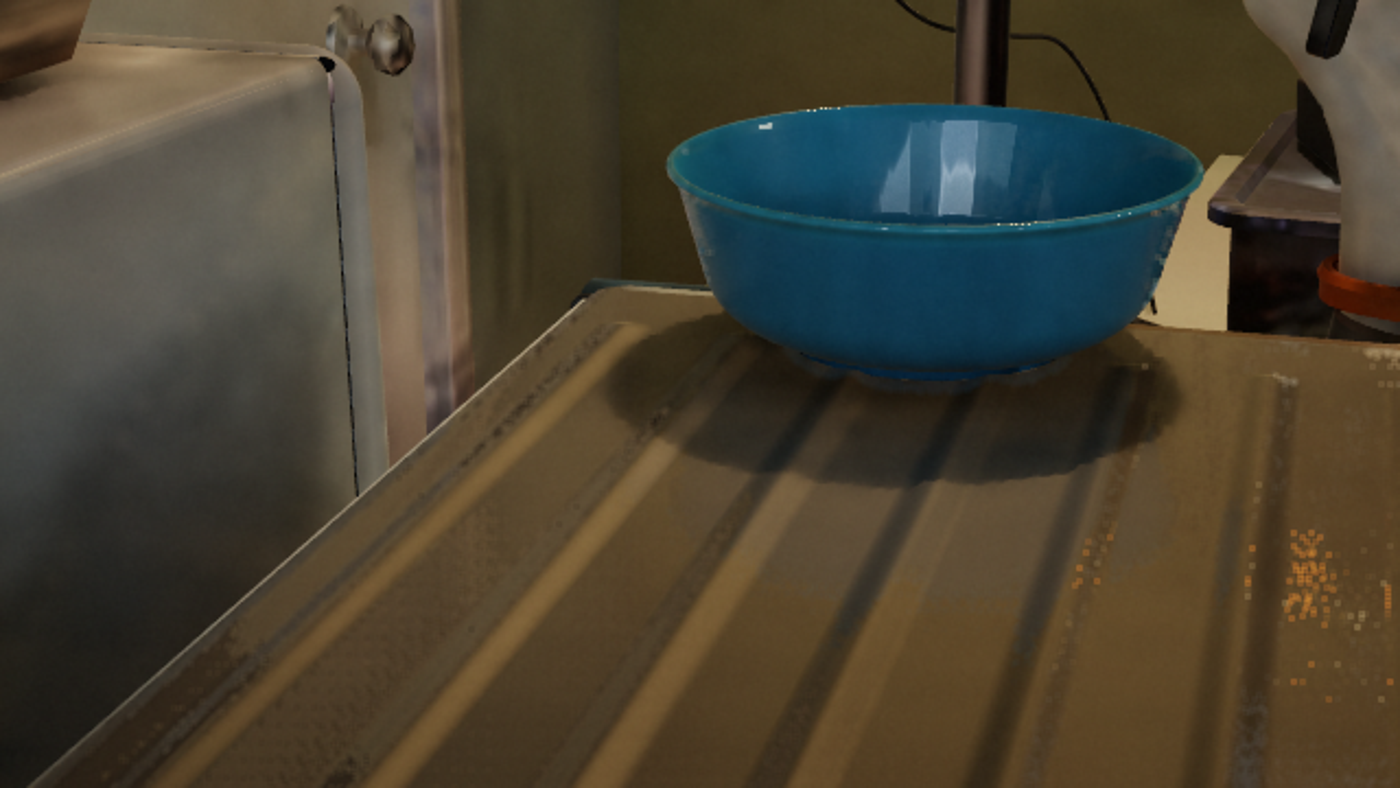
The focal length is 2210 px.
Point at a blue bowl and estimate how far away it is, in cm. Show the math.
Location: (856, 257)
Opposite edges: (695, 241), (1171, 241)
Size in pixels = 1171 - 695 = 476 px
Actual size ≈ 9.9 cm
Depth = focal length · actual size / size in pixels = 2210 · 9.9 / 476 = 46.0 cm
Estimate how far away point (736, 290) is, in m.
0.465
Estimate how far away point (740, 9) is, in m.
2.616
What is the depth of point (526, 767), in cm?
31.2
